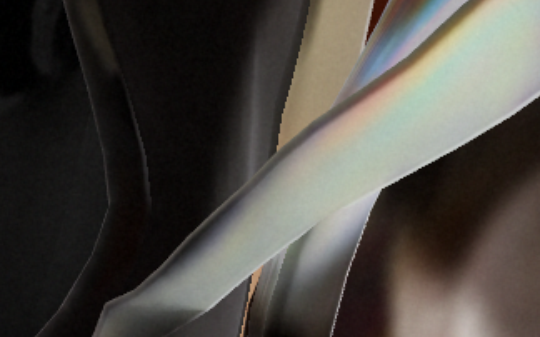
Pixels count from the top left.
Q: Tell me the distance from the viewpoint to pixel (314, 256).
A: Roughly 8.4 cm.
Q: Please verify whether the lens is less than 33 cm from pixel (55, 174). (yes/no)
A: Yes.
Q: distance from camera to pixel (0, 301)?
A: Roughly 23.2 cm.
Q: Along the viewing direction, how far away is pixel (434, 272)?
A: Roughly 10.3 cm.
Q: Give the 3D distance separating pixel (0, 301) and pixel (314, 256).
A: Roughly 15.8 cm.
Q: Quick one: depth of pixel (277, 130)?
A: Roughly 24.4 cm.
